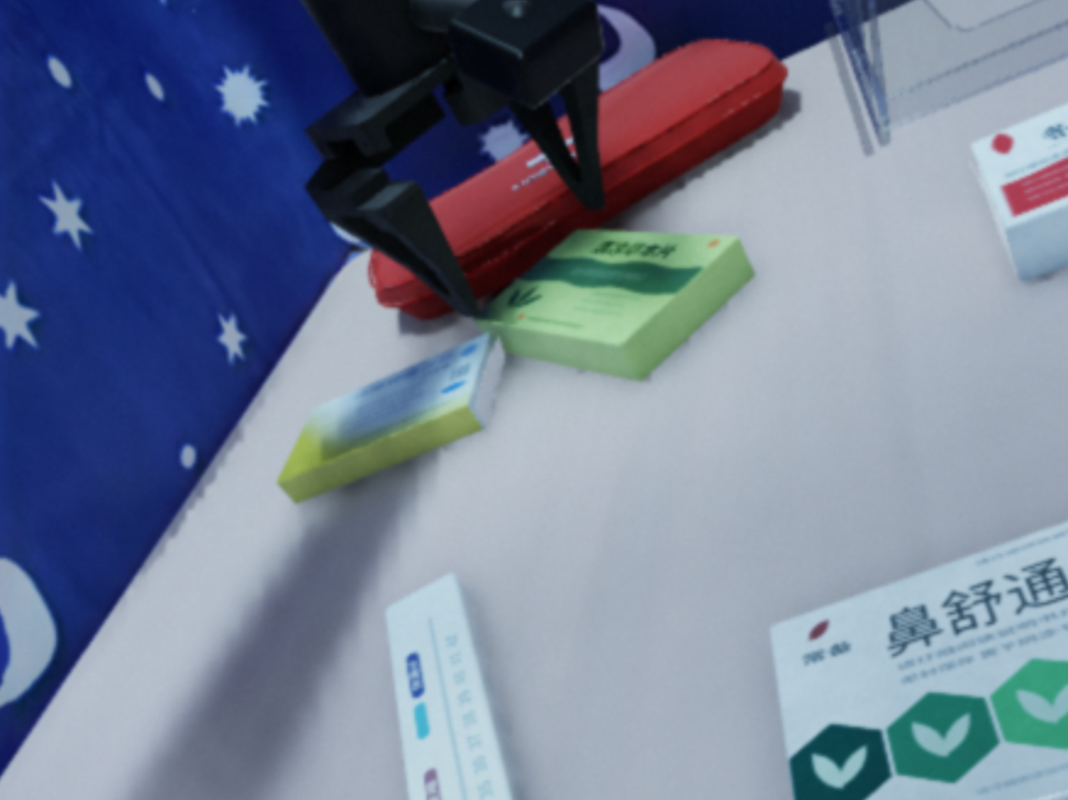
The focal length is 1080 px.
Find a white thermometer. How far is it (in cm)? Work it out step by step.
Pixel: (462, 710)
Edge pixels: (405, 755), (504, 728)
Size in the image = sqrt((504 - 405)^2 + (755 - 728)^2) = 103 px
Physical size: about 3.1 cm
Depth = focal length * physical size / size in the image = 1080 * 3.1 / 103 = 32.5 cm
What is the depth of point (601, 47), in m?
0.406
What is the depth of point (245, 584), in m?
0.476
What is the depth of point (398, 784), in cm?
33.1
